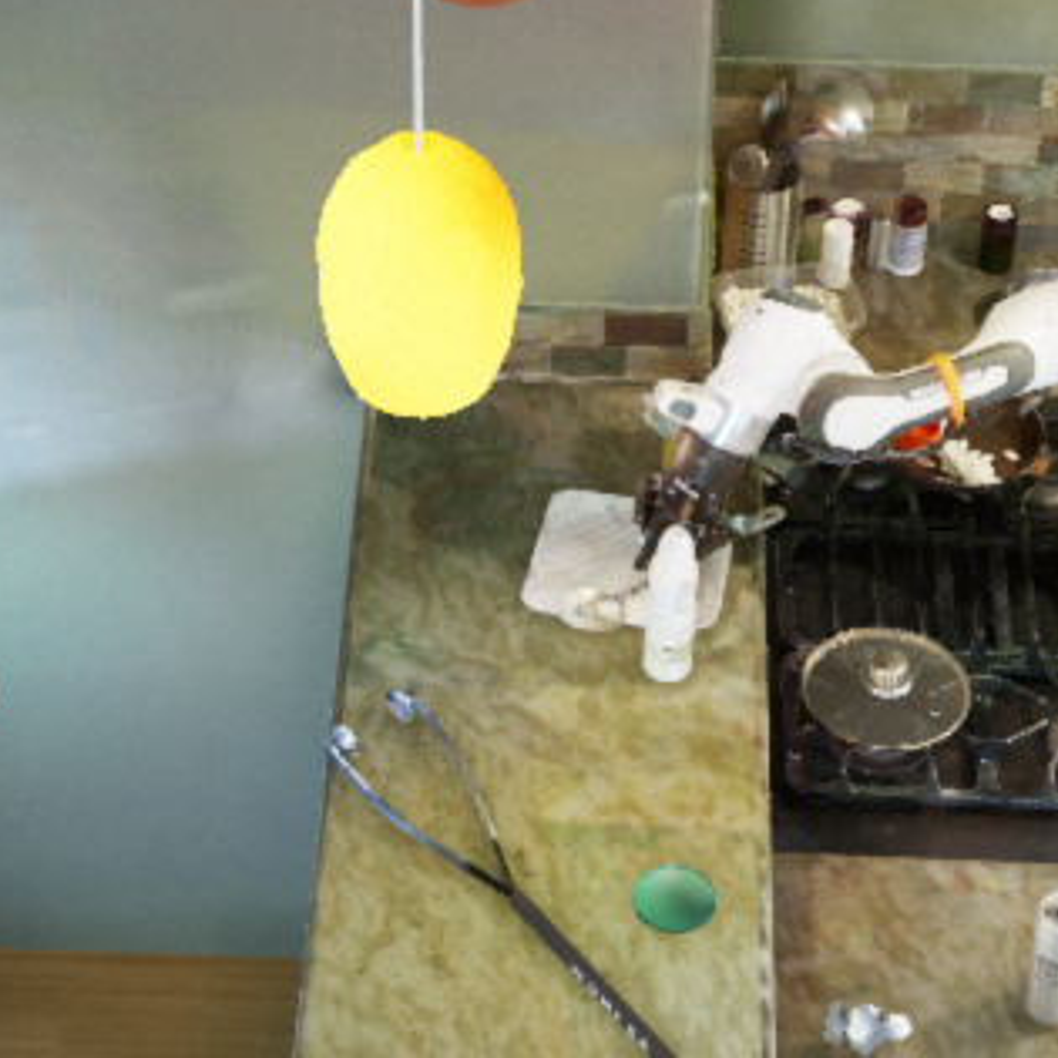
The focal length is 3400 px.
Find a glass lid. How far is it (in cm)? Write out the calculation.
Location: (911, 670)
Edges: (799, 690), (970, 690)
Span in pixels = 970 − 799 = 171 px
Actual span ≈ 19.3 cm
Depth = focal length × actual span / span in pixels = 3400 × 19.3 / 171 = 383.7 cm
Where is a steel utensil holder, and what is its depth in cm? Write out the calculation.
Location: (757, 236)
Edges: (726, 209), (799, 214)
Span in pixels = √((799 − 726)² + (214 − 209)²) = 73 px
Actual span ≈ 9.4 cm
Depth = focal length × actual span / span in pixels = 3400 × 9.4 / 73 = 437.8 cm
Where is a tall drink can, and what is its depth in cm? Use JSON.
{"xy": [1049, 982], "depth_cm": 351.1}
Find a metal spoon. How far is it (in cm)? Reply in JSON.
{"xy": [586, 616], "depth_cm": 375.8}
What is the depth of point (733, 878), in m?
3.492
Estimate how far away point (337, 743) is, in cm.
358.6
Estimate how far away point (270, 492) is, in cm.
422.0
